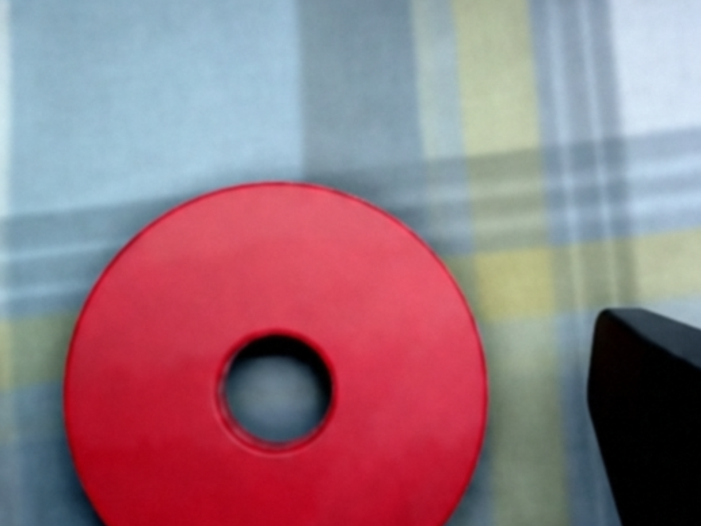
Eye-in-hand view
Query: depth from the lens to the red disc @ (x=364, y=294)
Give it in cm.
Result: 9
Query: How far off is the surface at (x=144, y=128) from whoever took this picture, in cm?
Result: 10
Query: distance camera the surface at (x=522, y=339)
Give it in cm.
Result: 10
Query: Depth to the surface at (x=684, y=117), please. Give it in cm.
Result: 10
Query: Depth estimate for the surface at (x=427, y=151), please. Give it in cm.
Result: 10
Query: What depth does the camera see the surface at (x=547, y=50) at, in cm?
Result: 10
